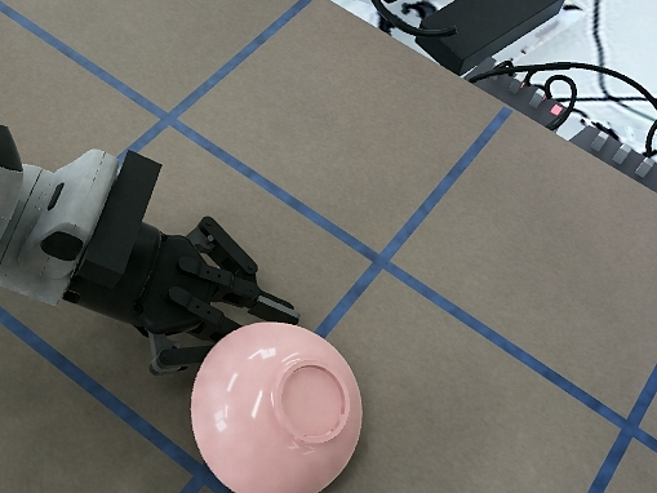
In terms of distance to the camera, between the pink bowl at (271, 416) and the spot at (196, 142) the larger belongs to the spot at (196, 142).
For the spot at (202, 111) versus the spot at (457, 431), the deeper object is the spot at (202, 111).
The z-distance from the camera to the spot at (282, 359) is 0.571 m.
The scene depth at the spot at (58, 198) is 0.540 m.
The actual distance between the spot at (202, 111) and the pink bowl at (271, 416) is close to 0.347 m.
